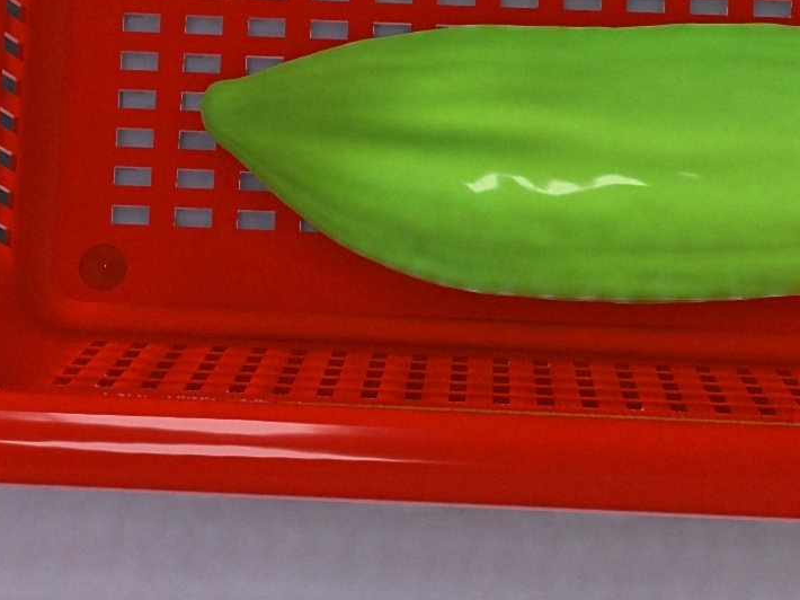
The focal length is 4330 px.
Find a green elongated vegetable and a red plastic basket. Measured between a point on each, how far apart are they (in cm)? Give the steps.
Green elongated vegetable: pixel (523, 179), depth ≈ 76.6 cm
Red plastic basket: pixel (6, 331), depth ≈ 78.7 cm
Difference across the image ≈ 9.7 cm
Depth difference = 78.7 − 76.6 = 2.1 cm
Straight-line distance = √(difference across the image² + depth difference²) = √(9.7² + 2.1²) = 9.9 cm
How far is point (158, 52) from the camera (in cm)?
82.2
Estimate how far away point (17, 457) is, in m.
0.709
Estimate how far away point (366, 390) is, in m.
0.733
